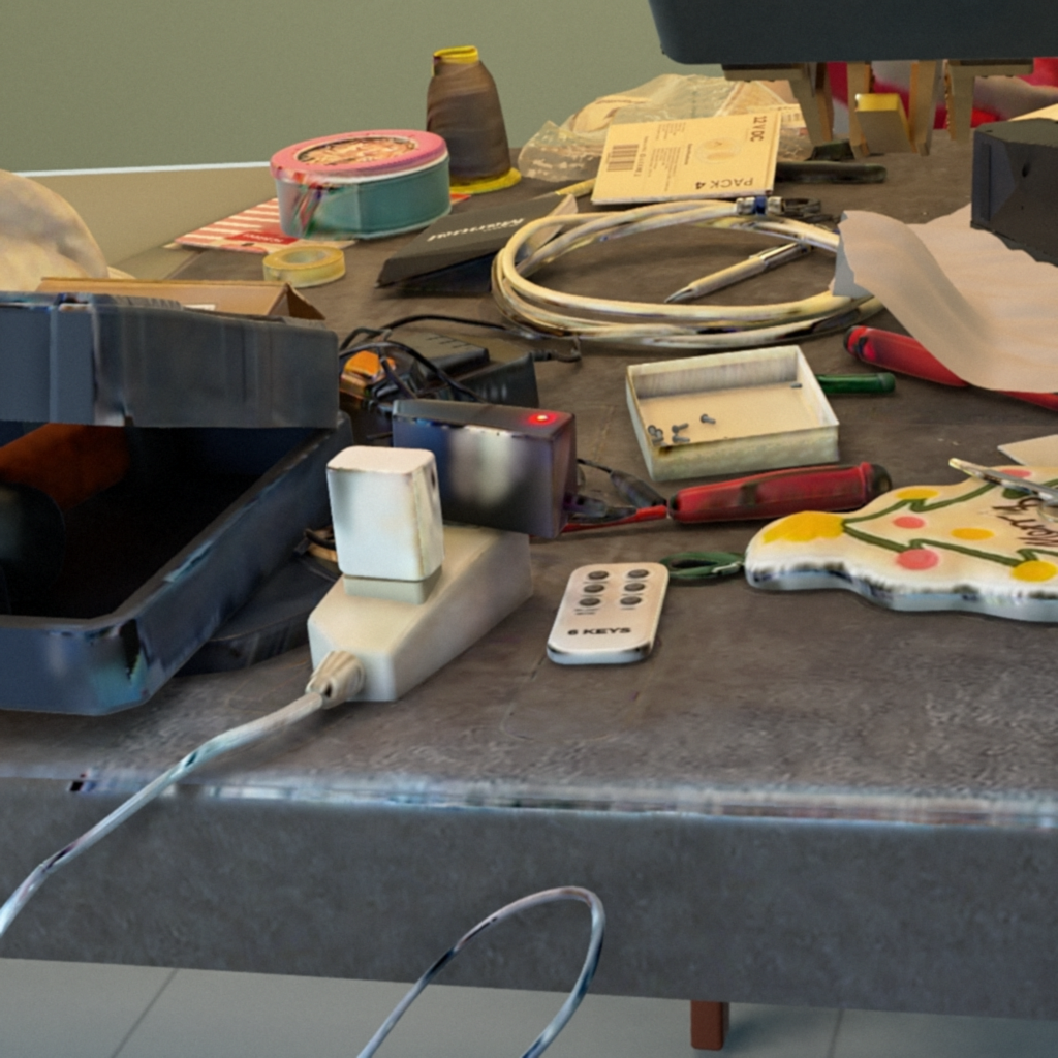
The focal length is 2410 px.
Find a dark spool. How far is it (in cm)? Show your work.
Location: (450, 87)
Endpoints: (444, 48), (483, 191)
Apparent size = sqrt((483 - 444)^2 + (191 - 48)^2) = 148 px
True size ≈ 9.9 cm
Depth = focal length * true size / apparent size = 2410 * 9.9 / 148 = 161.2 cm
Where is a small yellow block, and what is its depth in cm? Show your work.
Location: (875, 110)
Endpoints: (859, 123), (908, 123)
Apparent size = 908 - 859 = 49 px
True size ≈ 2.0 cm
Depth = focal length * true size / apparent size = 2410 * 2.0 / 49 = 98.4 cm
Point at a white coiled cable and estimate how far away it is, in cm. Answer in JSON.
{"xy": [728, 325], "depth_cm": 118.7}
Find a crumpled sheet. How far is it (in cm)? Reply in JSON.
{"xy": [1013, 302], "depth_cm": 115.1}
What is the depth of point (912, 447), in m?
1.03
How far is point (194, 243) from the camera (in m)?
1.50
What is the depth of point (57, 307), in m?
0.81
